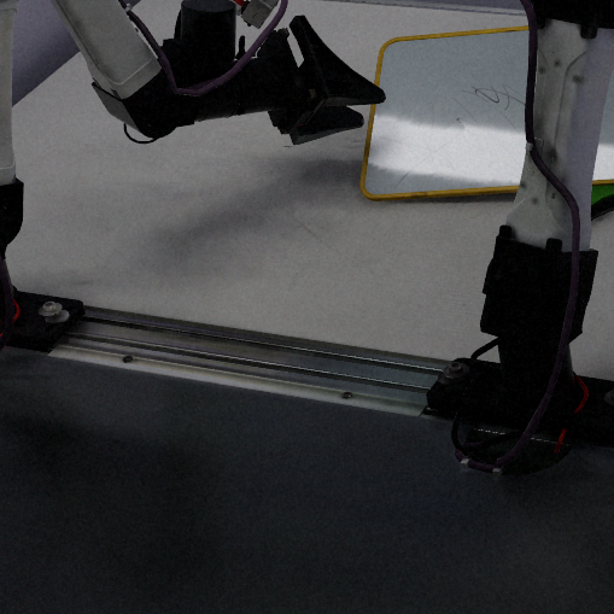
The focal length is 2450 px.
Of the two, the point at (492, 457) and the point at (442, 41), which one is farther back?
the point at (442, 41)
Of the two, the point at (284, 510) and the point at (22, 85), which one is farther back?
the point at (22, 85)
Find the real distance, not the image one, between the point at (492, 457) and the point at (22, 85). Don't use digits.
one hundred five centimetres
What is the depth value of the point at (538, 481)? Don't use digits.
two hundred eight centimetres
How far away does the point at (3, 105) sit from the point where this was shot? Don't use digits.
two hundred thirty-seven centimetres
